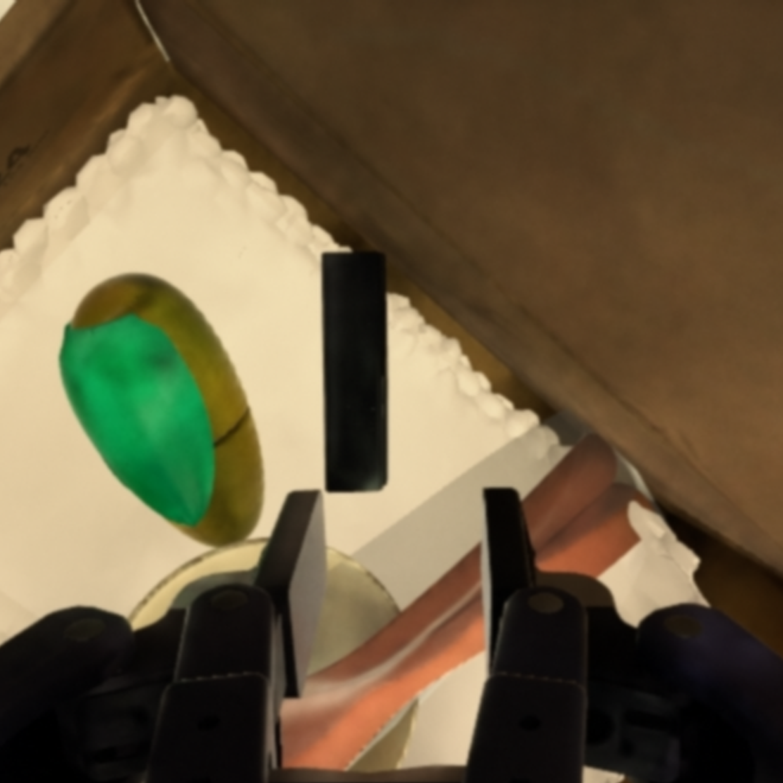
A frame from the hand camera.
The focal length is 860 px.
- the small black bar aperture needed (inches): 0.8
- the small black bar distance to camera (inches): 9.5
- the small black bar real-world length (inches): 2.7
